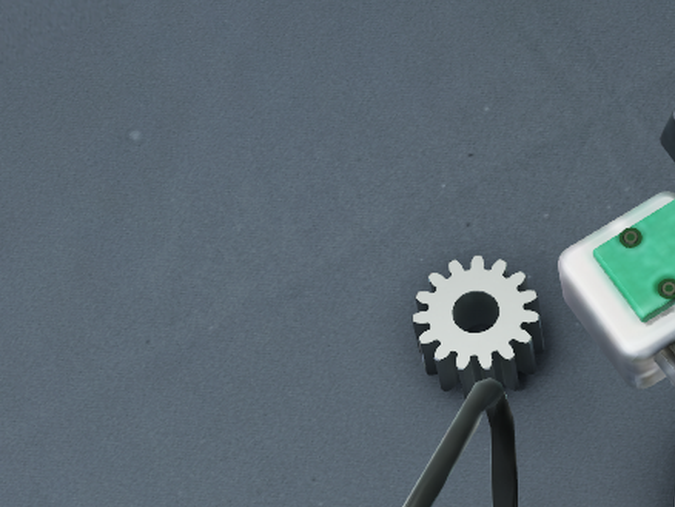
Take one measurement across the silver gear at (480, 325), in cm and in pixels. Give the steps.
Real size: about 4.3 cm
Edges: (416, 336), (540, 316)
Size in pixels = sqrt((540 - 416)^2 + (336 - 316)^2) = 126 px
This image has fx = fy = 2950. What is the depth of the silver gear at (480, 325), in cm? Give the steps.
Distance = focal length * real size / size in pixels = 2950 * 4.3 / 126 = 100.7 cm
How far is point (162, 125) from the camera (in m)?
1.040
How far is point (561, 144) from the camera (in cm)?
102.9
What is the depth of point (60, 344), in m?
1.002
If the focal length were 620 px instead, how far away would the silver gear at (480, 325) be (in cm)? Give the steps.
Distance = focal length * real size / size in pixels = 620 * 4.3 / 126 = 21.2 cm
